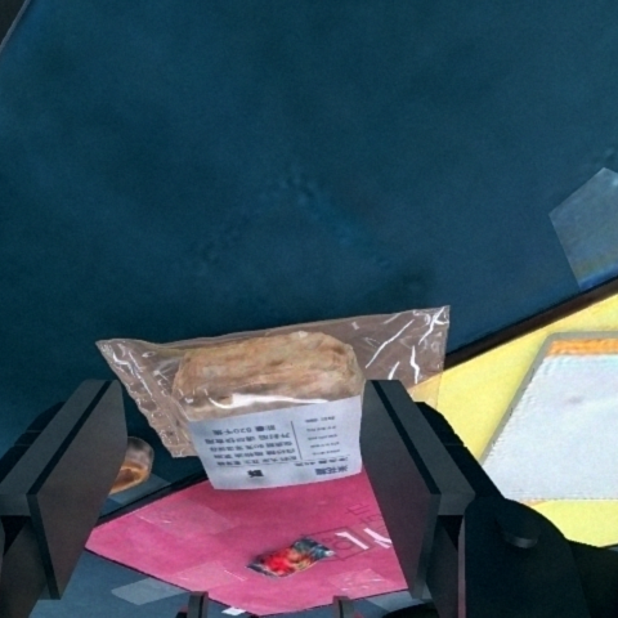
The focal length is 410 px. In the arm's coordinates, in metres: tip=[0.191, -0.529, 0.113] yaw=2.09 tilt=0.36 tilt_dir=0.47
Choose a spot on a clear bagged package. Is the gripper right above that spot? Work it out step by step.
Clear bagged package: pixel (276, 392)
Where the gripper would land: (252, 236)
Offset right in the image ≈ 0.011 m
Offset up in the image ≈ -0.050 m
Image right, in the arm's axes = (cos(yaw), sin(yaw)) = (cos(2.09), sin(2.09)) = (-0.496, 0.868)
Image up, in the arm's axes = (-sin(yaw), cos(yaw)) = (-0.868, -0.496)
Move = offset right × image right + offset up × image up = 0.011 × (-0.496, 0.868) + (-0.050) × (-0.868, -0.496) = (0.038, 0.034) m
New position = tip + move = (0.191, -0.529) + (0.038, 0.034) = (0.229, -0.495) m
Distance to move = √(0.038² + 0.034²) = 0.051 m
Lined up (within 0.02 m)? 0.051 ≥ 0.02, so no
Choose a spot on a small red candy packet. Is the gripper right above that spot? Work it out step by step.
Small red candy packet: pixel (313, 550)
Where the gripper would land: (252, 236)
Offset right in the image ≈ 0.051 m
Offset up in the image ≈ -0.296 m
Image right, in the arm's axes = (cos(yaw), sin(yaw)) = (cos(2.09), sin(2.09)) = (-0.496, 0.868)
Image up, in the arm's axes = (-sin(yaw), cos(yaw)) = (-0.868, -0.496)
Move = offset right × image right + offset up × image up = 0.051 × (-0.496, 0.868) + (-0.296) × (-0.868, -0.496) = (0.232, 0.191) m
New position = tip + move = (0.191, -0.529) + (0.232, 0.191) = (0.423, -0.338) m
Distance to move = √(0.232² + 0.191²) = 0.301 m
Lined up (within 0.02 m)? 0.301 ≥ 0.02, so no
